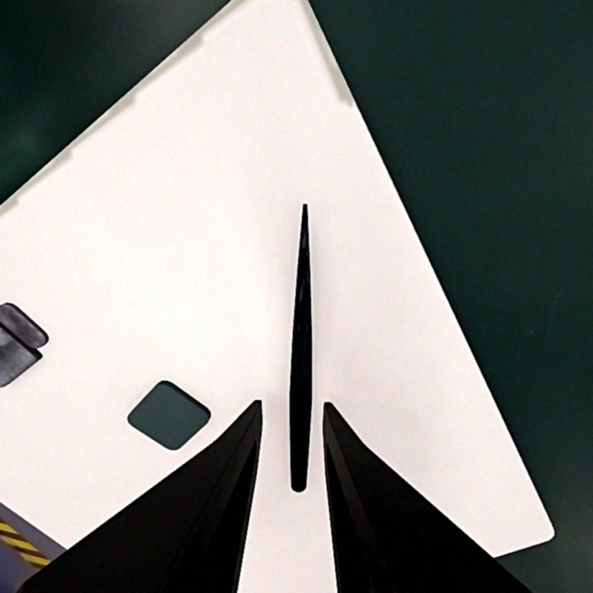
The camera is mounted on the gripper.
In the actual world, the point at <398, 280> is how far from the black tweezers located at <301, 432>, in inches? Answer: 3.1 in
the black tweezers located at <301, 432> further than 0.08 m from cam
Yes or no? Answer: Yes
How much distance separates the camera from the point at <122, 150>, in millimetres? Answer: 87 mm
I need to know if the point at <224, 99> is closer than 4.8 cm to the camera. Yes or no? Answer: No
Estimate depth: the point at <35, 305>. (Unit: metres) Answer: 0.106 m
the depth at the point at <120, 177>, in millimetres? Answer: 90 mm
